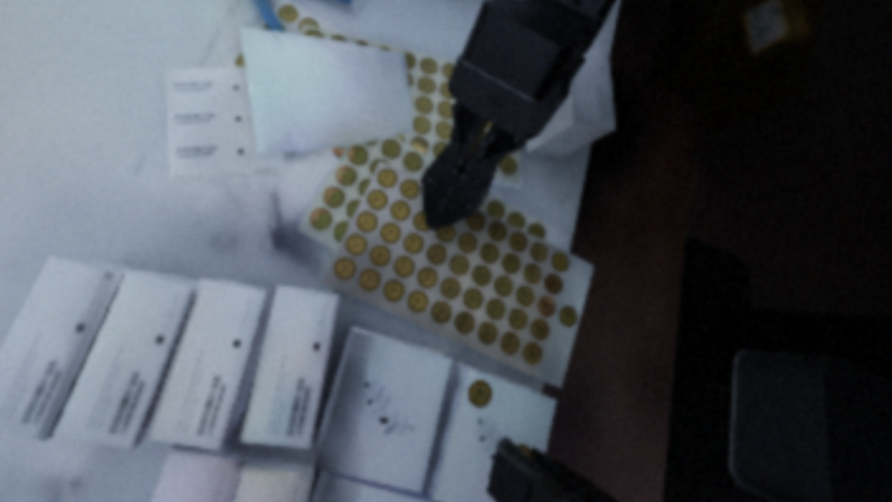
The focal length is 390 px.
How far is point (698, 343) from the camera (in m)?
0.800
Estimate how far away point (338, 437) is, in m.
0.304
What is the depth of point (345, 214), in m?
0.390
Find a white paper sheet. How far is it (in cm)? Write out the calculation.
Position in the image: (318, 112)
Opposite edges: (248, 90), (407, 76)
Apparent size = sqrt((407 - 248)^2 + (90 - 76)^2) = 160 px
True size ≈ 16.7 cm
Distance = focal length * true size / apparent size = 390 * 16.7 / 160 = 40.7 cm
